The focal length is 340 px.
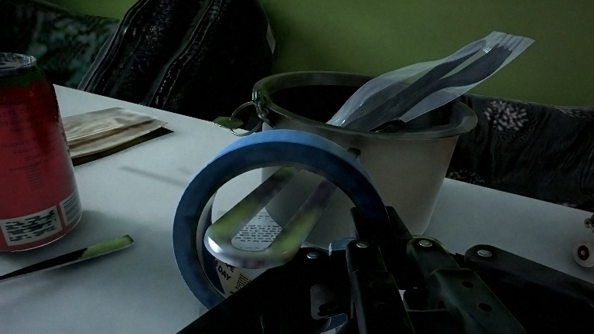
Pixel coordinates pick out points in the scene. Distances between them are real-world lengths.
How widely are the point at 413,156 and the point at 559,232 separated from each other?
0.203 meters

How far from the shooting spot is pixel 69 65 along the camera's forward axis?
3.588 ft

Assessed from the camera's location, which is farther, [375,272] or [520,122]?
[520,122]

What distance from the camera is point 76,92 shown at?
21.49 inches

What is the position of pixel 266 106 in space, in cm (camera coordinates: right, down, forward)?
(-2.1, -4.1, 23.3)

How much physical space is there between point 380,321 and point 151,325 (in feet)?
0.537

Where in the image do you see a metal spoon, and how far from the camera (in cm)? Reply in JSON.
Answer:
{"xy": [107, 249], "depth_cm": 24.0}

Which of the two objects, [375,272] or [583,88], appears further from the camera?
[583,88]

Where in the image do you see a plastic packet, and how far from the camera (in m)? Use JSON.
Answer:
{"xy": [476, 59], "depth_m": 0.283}

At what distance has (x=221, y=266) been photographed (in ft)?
0.558

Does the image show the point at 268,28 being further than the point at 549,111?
Yes

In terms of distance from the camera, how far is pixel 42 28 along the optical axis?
3.560 feet

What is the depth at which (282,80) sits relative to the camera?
1.032ft

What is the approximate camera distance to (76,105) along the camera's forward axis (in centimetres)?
49.4

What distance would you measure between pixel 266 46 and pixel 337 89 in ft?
1.821

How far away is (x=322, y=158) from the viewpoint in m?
0.136

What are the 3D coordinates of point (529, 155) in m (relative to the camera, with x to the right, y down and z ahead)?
(0.477, -0.023, 0.705)

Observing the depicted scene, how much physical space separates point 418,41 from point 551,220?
64.1 centimetres

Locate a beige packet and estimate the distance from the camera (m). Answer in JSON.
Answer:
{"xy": [122, 125], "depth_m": 0.411}

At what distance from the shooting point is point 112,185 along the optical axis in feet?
1.044
